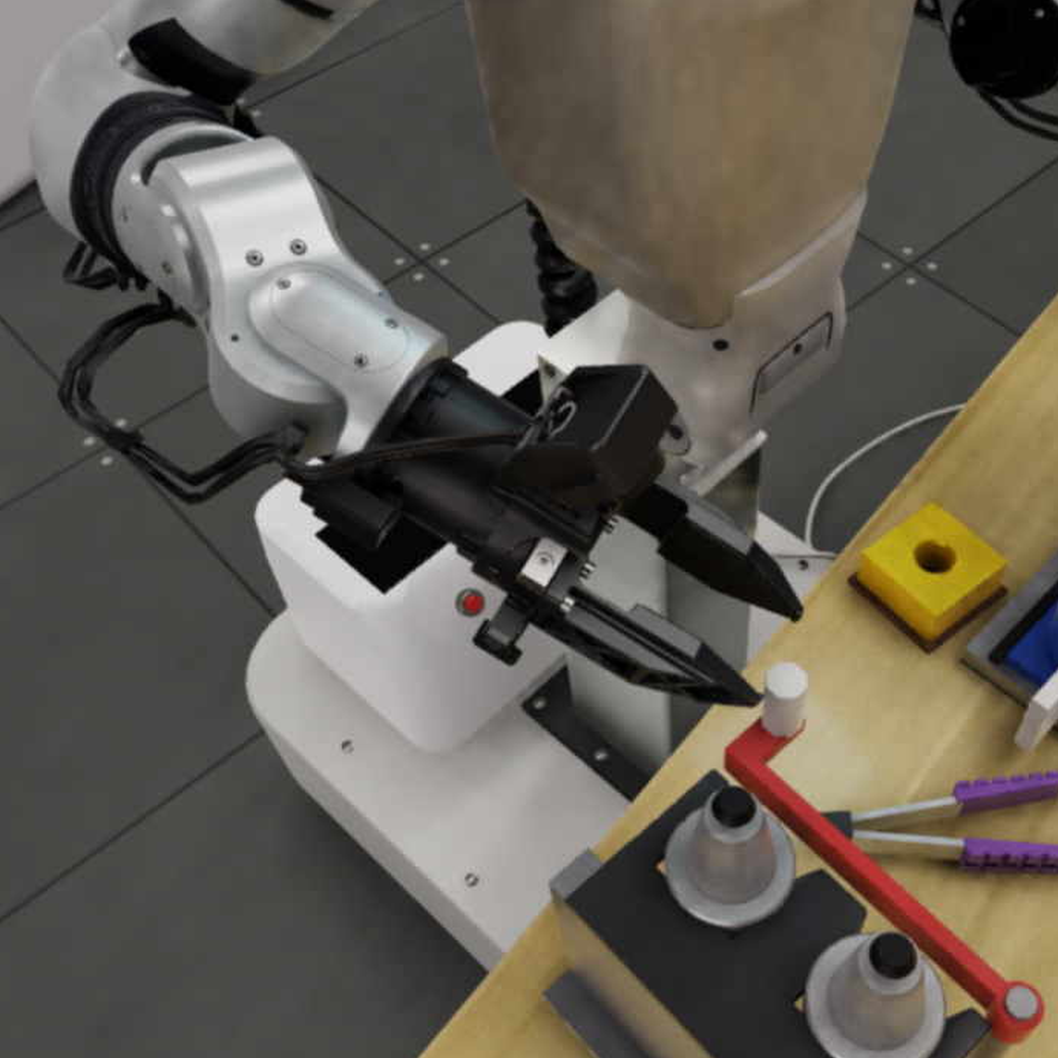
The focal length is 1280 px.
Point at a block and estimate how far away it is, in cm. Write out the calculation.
Position in the image: (925, 594)
Endpoints: (886, 535), (976, 616)
Size in the image = √((976 - 886)² + (616 - 535)²) = 121 px
Physical size ≈ 5.7 cm
Distance from the camera = focal length · physical size / size in the image = 1280 · 5.7 / 121 = 60.3 cm
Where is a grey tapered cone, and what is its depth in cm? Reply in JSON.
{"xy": [888, 1002], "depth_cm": 36.6}
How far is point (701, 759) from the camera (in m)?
0.56
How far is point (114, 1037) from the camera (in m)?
1.22
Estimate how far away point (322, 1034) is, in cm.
122.2
